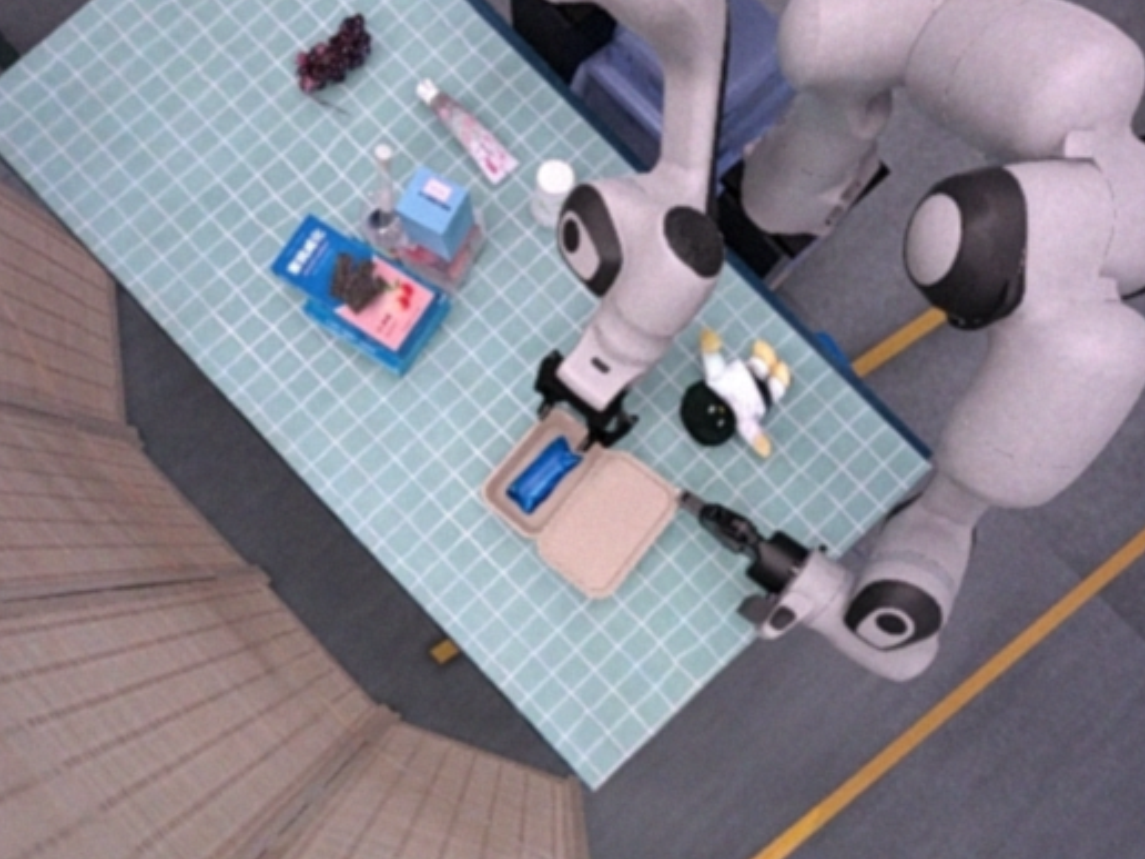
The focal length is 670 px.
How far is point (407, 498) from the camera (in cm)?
98.9
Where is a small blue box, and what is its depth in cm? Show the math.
Pixel: (449, 211)
Endpoints: (404, 194), (467, 231)
Span in pixels = sqrt((467 - 404)^2 + (231 - 194)^2) = 73 px
Actual span: about 10.1 cm
Distance = focal length * actual span / span in pixels = 670 * 10.1 / 73 = 92.7 cm
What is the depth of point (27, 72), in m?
1.034
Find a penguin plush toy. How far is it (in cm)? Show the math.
Pixel: (715, 418)
Endpoints: (694, 382), (772, 405)
Span in pixels = sqrt((772 - 694)^2 + (405 - 382)^2) = 81 px
Actual span: about 12.1 cm
Distance = focal length * actual span / span in pixels = 670 * 12.1 / 81 = 100.1 cm
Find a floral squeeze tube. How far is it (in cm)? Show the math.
Pixel: (493, 167)
Endpoints: (432, 99), (508, 175)
Span in pixels = sqrt((508 - 432)^2 + (175 - 99)^2) = 107 px
Actual span: about 15.5 cm
Distance = focal length * actual span / span in pixels = 670 * 15.5 / 107 = 97.1 cm
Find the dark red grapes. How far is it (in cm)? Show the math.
Pixel: (342, 41)
Endpoints: (297, 85), (366, 33)
Span in pixels = sqrt((366 - 297)^2 + (85 - 33)^2) = 86 px
Actual span: about 13.2 cm
Distance = focal length * actual span / span in pixels = 670 * 13.2 / 86 = 102.8 cm
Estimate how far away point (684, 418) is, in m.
0.969
